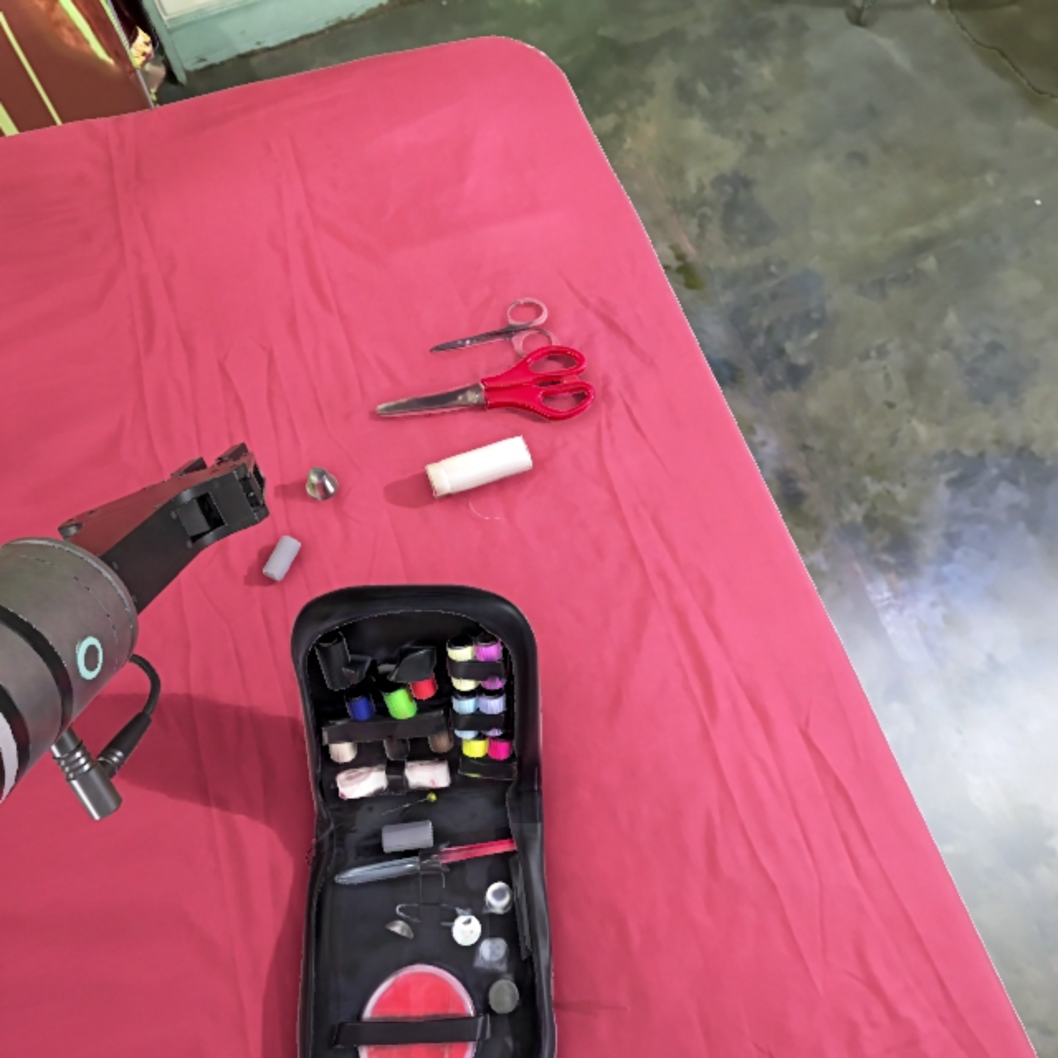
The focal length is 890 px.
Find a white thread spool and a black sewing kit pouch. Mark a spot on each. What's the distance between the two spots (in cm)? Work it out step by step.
White thread spool: pixel (448, 470), depth ~ 54.1 cm
Black sewing kit pouch: pixel (422, 739), depth ~ 45.6 cm
Gap across the image ~ 14.4 cm
Depth gap = 54.1 - 45.6 = 8.5 cm
Distance = sqrt(gap across the image**2 + depth gap**2) = sqrt(14.4**2 + 8.5**2) = 16.7 cm
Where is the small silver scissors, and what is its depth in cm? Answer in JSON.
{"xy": [457, 344], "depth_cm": 60.3}
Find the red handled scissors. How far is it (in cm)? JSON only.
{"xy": [521, 387], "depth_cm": 58.4}
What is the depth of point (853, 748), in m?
0.497
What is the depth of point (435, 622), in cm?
42.4
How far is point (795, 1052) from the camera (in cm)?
43.4
